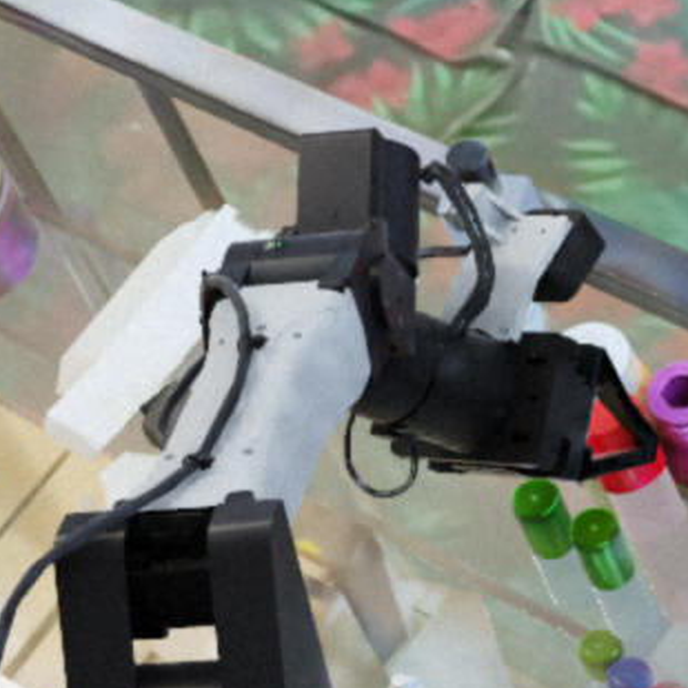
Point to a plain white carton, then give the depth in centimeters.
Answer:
(140,322), 202.2 centimeters

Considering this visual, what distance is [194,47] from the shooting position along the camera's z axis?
216.5 cm

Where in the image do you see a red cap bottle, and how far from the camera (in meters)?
(673, 562), 1.800 meters

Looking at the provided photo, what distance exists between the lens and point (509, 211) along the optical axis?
1.735 meters

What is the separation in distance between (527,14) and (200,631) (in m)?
1.578

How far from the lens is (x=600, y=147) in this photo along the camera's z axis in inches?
128.54

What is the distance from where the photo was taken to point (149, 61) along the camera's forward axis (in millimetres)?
2169

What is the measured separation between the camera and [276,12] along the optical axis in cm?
347.9

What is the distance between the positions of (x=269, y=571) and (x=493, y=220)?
1.327 ft

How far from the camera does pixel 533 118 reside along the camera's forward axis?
3.308m

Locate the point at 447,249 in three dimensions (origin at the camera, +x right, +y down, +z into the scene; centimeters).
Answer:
(5.2, -4.7, 178.2)

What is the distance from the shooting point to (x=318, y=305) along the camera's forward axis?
153.1 centimetres

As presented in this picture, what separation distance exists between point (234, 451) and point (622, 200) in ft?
5.954

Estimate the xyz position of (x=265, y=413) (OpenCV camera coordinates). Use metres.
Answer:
(-0.032, 0.029, 1.462)

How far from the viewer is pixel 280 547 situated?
138.6 centimetres
